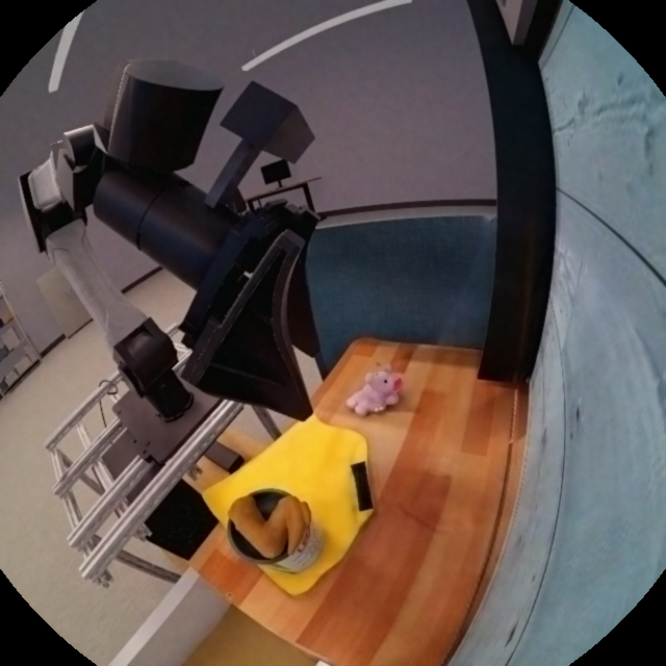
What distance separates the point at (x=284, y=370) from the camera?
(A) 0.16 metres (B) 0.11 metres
A

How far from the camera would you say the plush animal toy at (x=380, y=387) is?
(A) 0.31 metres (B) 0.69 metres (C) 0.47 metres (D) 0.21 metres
A

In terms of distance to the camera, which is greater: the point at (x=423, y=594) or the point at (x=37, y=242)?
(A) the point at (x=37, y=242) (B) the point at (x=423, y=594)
A

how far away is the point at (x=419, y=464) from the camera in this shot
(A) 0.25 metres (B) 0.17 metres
A

